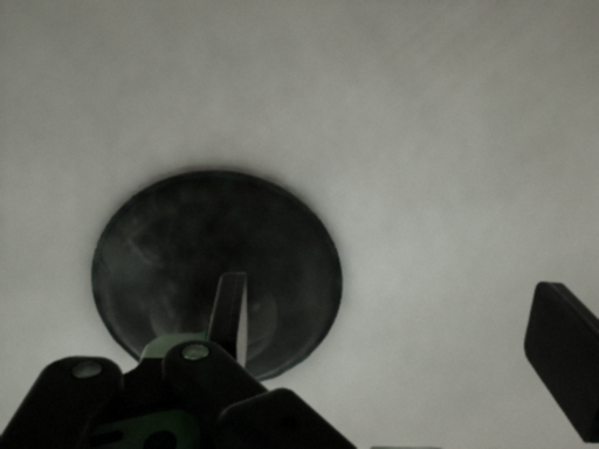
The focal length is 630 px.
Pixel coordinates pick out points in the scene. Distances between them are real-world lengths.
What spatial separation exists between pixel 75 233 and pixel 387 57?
127 mm

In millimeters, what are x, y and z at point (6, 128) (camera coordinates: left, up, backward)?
(99, 33, -213)

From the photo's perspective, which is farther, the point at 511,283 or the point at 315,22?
the point at 511,283

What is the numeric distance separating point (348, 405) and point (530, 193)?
116mm

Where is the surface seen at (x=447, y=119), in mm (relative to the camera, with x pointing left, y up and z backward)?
(-51, 36, -218)

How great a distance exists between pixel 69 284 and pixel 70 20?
0.098 metres

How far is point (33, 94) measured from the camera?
208 millimetres

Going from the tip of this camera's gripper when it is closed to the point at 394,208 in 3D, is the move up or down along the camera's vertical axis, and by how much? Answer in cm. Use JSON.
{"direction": "up", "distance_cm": 2.5}

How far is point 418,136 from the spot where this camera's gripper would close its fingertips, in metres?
0.072

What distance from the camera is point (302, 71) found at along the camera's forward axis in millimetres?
209

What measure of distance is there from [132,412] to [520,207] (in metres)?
0.170

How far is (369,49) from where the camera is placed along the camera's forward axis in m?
0.206

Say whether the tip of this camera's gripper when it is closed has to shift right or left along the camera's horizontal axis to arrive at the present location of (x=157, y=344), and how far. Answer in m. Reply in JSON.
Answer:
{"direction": "left", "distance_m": 0.052}

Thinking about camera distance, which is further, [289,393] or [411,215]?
[411,215]

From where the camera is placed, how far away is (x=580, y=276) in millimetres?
247

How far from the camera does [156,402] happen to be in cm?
11.1

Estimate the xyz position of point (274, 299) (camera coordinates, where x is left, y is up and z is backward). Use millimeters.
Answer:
(9, -26, -221)

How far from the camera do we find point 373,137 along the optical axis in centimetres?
21.9

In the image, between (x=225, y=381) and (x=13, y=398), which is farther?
(x=13, y=398)

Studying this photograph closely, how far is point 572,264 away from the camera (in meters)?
0.244

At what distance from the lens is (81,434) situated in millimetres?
95

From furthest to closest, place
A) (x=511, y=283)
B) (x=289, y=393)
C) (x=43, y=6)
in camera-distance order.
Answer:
(x=511, y=283), (x=43, y=6), (x=289, y=393)

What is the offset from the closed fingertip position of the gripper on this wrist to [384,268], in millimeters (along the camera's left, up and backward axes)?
(-10, 3, -70)

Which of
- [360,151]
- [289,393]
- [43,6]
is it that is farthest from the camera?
[360,151]

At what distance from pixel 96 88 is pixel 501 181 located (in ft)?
0.474

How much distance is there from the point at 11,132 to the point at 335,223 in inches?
4.59

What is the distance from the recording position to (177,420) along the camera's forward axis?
4.40 inches
